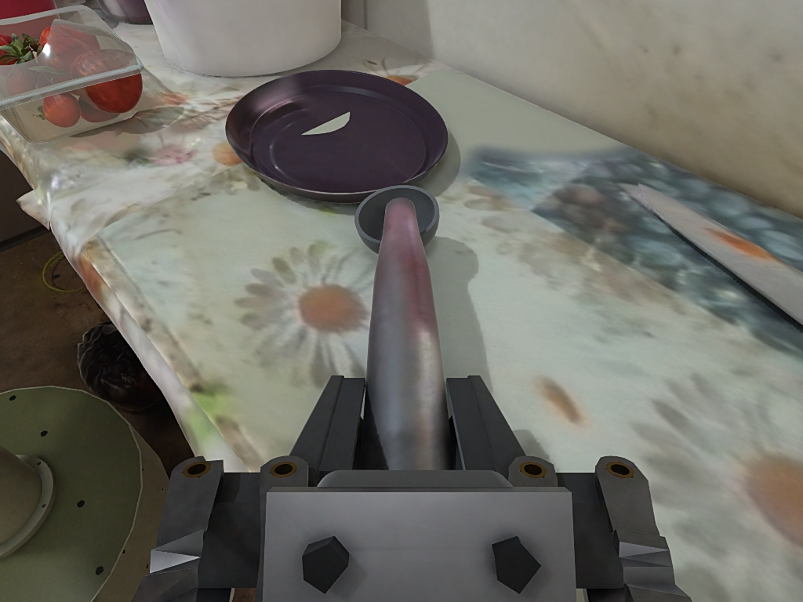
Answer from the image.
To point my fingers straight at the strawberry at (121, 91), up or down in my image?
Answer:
up
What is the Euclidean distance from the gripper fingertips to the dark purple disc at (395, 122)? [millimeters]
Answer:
253mm
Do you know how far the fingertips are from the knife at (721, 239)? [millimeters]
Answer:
212mm
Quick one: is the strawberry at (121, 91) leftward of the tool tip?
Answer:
yes
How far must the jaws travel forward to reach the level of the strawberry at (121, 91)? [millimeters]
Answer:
213mm
